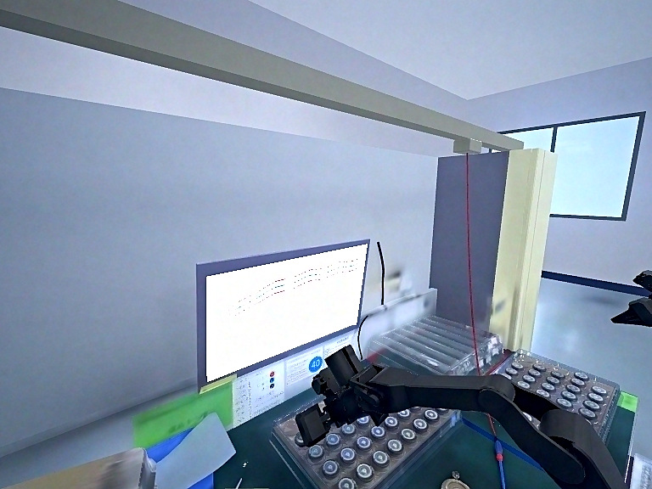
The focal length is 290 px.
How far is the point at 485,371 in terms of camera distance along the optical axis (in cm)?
98.1

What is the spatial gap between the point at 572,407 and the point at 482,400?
64.0 centimetres

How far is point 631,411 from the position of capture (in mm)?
816

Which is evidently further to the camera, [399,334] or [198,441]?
[399,334]

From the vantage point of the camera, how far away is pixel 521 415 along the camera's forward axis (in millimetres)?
361

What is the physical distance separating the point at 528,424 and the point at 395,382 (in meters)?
0.19

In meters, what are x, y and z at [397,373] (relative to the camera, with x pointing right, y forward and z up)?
(0.128, 0.523, -0.230)

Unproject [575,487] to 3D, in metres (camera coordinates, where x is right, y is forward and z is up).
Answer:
(0.283, 0.331, -0.276)

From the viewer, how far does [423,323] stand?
47.02 inches

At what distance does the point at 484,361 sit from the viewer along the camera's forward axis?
981mm

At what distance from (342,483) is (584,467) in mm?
409

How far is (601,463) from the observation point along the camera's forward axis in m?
0.33

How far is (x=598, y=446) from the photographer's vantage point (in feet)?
1.14

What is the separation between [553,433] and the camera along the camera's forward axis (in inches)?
13.68

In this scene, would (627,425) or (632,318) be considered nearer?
(632,318)

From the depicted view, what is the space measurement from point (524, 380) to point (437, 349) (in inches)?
10.18

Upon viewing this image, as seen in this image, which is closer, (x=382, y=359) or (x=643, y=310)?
(x=643, y=310)
